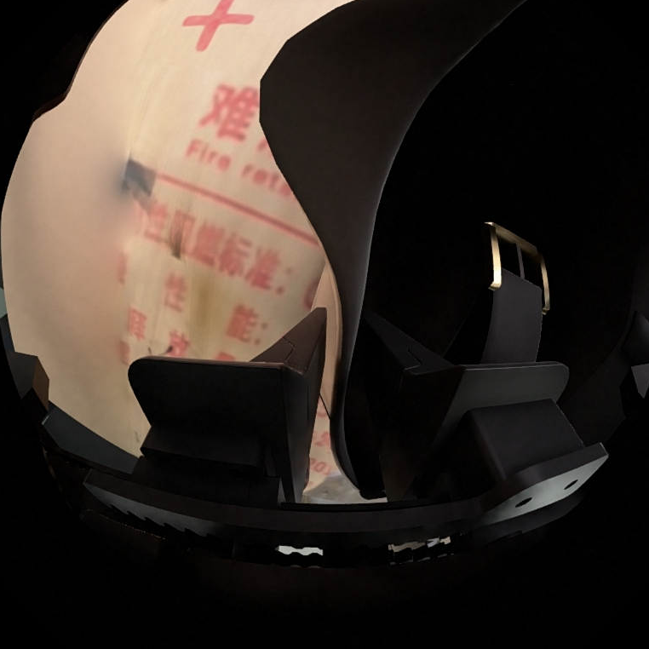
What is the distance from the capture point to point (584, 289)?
0.290 feet

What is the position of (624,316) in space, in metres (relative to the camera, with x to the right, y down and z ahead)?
(0.114, -0.003, 0.064)

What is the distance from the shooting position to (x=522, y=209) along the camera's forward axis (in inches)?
5.95

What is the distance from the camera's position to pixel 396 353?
7.2cm

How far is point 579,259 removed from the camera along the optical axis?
3.68 inches

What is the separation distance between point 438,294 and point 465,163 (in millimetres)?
90

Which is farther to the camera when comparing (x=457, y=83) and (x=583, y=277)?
(x=457, y=83)

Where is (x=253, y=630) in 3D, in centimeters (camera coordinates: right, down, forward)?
(-0.4, 1.9, 1.0)

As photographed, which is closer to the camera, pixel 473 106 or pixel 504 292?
pixel 504 292

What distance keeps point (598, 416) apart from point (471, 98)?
18.8 centimetres

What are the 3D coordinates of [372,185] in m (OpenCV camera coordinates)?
(0.013, -0.038, 0.070)

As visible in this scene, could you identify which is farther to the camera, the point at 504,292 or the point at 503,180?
the point at 503,180

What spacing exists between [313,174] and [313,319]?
5.2cm

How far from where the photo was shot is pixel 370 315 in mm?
101

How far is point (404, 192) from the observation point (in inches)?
5.84

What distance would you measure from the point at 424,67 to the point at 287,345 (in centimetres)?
9.2

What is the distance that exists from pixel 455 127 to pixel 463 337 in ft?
0.48

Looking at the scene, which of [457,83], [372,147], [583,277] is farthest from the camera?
[457,83]

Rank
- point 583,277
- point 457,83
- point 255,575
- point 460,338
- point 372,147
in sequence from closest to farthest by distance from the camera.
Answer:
point 255,575
point 372,147
point 583,277
point 457,83
point 460,338

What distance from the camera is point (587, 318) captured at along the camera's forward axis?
0.275ft

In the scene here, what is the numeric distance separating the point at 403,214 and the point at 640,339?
0.14m

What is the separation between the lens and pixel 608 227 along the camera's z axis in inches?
2.89

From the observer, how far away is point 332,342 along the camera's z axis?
0.13 meters
